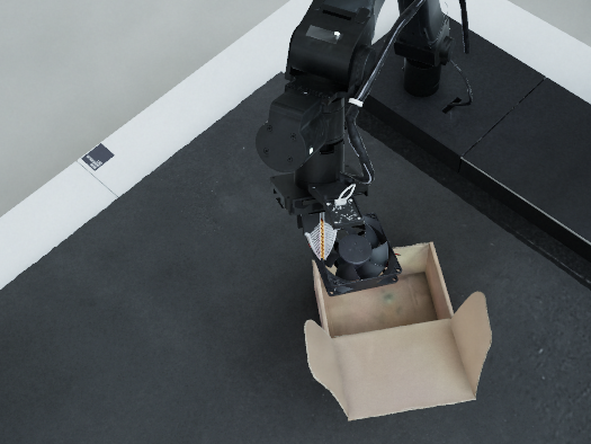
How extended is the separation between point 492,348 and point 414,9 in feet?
1.707

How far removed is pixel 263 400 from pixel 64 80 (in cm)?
163.9

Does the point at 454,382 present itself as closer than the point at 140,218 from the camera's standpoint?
Yes

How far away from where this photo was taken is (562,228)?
4.055ft

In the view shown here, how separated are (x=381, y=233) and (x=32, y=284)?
22.50 inches

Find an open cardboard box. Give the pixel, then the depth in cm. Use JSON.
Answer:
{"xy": [411, 365], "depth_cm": 106.5}

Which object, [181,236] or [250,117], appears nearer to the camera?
[181,236]

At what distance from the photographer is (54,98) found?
8.095ft

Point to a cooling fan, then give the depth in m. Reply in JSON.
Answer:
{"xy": [347, 258], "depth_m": 0.998}

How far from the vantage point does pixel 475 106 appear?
4.447 feet

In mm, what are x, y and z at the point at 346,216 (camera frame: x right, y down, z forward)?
(54, -5, 887)

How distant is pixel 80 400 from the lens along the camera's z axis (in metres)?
1.173

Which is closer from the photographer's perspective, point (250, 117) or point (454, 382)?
point (454, 382)

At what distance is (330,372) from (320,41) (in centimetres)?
41.1

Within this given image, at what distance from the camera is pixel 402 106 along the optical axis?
1.365 meters

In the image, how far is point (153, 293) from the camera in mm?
1256

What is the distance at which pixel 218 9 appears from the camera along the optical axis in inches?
103.31

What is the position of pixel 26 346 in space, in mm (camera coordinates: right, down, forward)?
(-394, 182, 1223)

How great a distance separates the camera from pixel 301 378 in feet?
3.838
